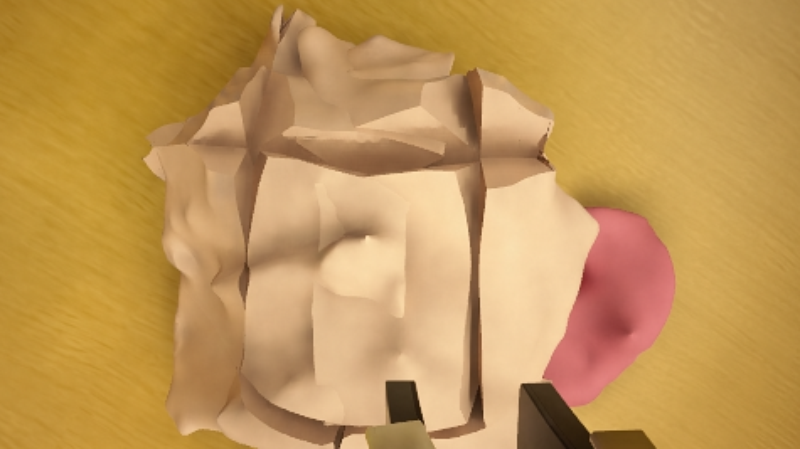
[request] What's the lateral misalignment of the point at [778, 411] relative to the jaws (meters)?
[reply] 0.201 m right.
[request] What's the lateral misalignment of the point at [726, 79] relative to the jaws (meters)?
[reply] 0.154 m right.
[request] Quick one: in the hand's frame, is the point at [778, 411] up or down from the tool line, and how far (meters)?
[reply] 0.098 m down.
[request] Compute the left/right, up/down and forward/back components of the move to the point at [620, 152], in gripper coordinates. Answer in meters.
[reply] 0.105 m right, 0.041 m up, 0.198 m forward.
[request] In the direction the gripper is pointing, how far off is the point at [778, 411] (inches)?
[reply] 8.1 in.
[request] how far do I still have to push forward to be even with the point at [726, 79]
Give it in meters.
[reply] 0.198 m.
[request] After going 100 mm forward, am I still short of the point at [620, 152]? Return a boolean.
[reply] True
